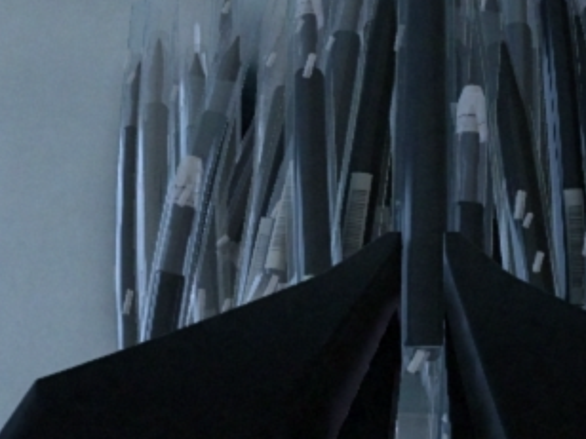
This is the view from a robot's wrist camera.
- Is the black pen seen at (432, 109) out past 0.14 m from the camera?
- no
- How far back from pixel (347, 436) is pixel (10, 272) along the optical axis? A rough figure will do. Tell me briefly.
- Depth difference is 0.12 m.
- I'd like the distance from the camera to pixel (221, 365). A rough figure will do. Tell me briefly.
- Its depth is about 0.04 m.
